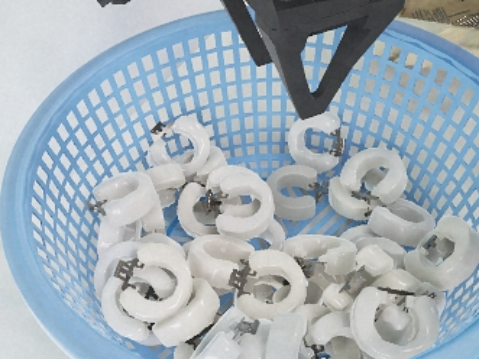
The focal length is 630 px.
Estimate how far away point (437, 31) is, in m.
0.476
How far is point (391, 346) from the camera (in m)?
0.299
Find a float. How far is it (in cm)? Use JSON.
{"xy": [321, 159], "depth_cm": 43.2}
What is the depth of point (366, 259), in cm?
31.9
